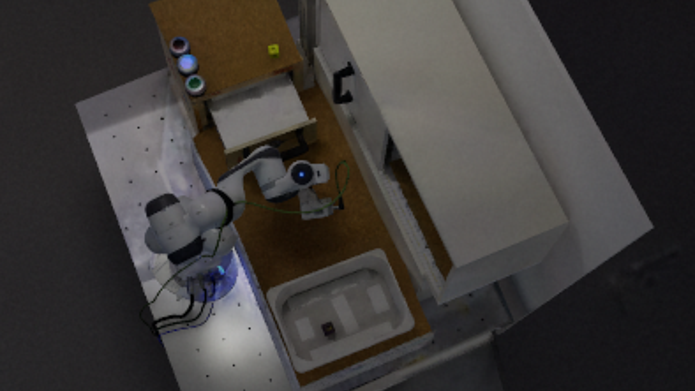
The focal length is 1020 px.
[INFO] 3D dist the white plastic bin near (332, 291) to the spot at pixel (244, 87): 0.8 meters.
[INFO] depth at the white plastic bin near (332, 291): 3.4 meters.
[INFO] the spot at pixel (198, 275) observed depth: 3.5 meters.
